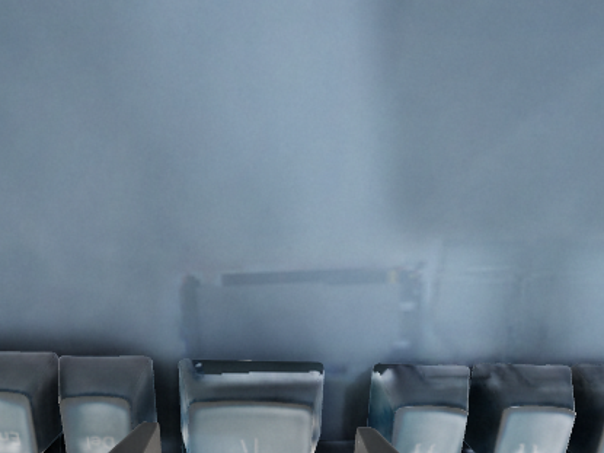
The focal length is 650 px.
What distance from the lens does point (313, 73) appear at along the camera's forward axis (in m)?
0.10

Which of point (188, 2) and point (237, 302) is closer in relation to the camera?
point (188, 2)

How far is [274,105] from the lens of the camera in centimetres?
10.5

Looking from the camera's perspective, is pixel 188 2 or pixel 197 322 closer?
pixel 188 2

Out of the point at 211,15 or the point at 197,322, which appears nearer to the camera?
the point at 211,15

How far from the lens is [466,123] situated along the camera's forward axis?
0.353 ft

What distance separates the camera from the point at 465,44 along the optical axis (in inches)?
4.05

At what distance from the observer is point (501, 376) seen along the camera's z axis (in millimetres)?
122

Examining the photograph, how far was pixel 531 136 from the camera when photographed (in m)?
0.11

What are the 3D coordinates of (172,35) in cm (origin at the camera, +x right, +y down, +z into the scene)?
(-2.0, -3.0, 10.0)

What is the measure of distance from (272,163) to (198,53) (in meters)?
0.02

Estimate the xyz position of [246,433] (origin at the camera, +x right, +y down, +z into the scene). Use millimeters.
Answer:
(-10, 38, 118)

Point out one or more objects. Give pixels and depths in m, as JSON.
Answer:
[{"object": "keyboard keycap", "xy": [214, 433], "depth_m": 0.117}]

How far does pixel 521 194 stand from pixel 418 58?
0.03 meters

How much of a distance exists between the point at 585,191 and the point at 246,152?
2.25 inches

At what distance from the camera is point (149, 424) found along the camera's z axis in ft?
0.34

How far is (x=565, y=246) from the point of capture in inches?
4.60

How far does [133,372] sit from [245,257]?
3.0 cm
